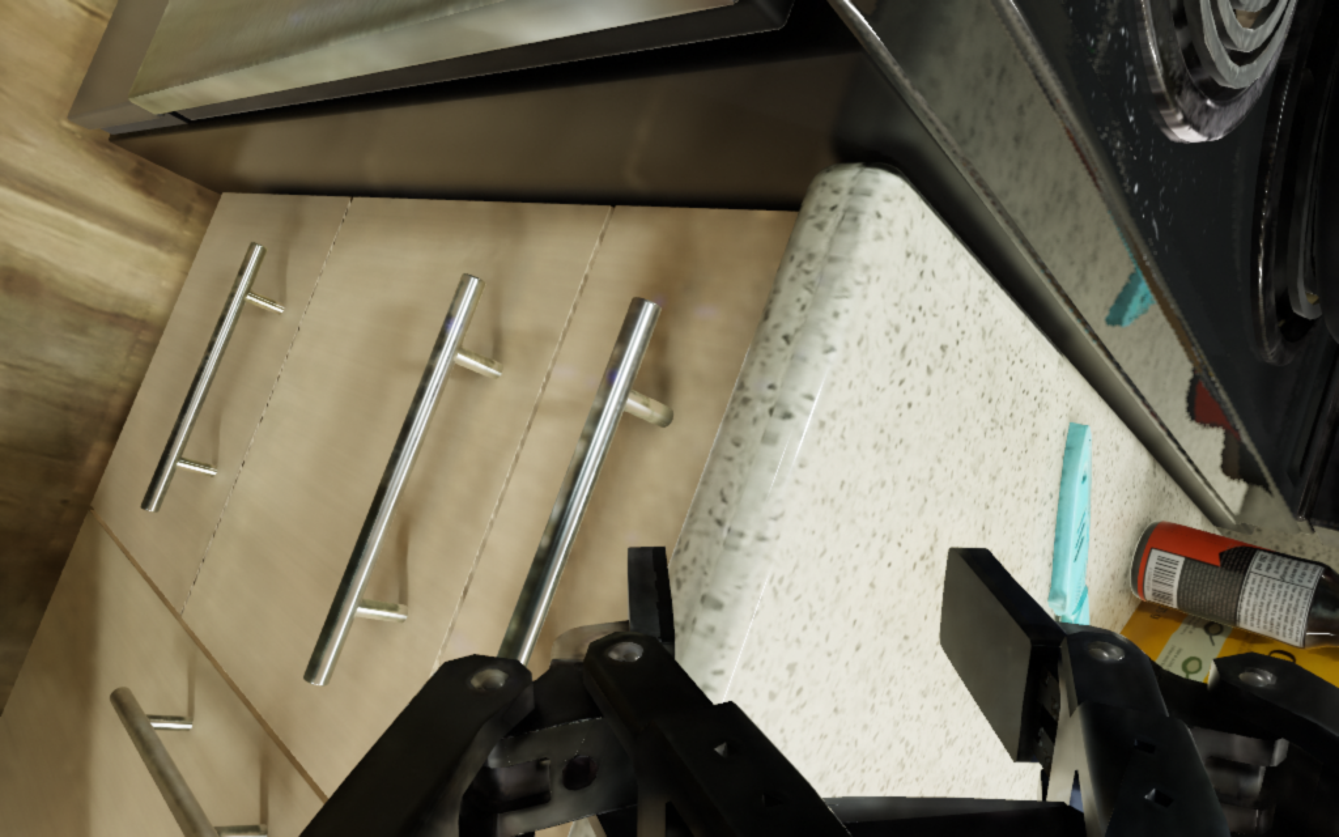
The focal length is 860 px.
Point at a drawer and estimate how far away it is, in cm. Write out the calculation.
Pixel: (199, 347)
Opposite edges: (136, 560), (286, 195)
Span in pixels = √((286 - 136)² + (560 - 195)²) = 395 px
Physical span ≈ 31.4 cm
Distance from the camera = focal length × physical span / span in pixels = 860 × 31.4 / 395 = 68.4 cm
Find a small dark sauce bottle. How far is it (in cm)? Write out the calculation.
Pixel: (1280, 604)
Opposite edges: (1229, 626), (1251, 544)
Span in pixels = √((1251 - 1229)² + (626 - 544)²) = 85 px
Physical span ≈ 4.9 cm
Distance from the camera = focal length × physical span / span in pixels = 860 × 4.9 / 85 = 49.6 cm
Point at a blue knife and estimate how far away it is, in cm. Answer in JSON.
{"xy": [1071, 591], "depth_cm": 43.4}
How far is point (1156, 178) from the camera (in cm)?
29.6
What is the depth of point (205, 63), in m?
0.494
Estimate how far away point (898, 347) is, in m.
0.291
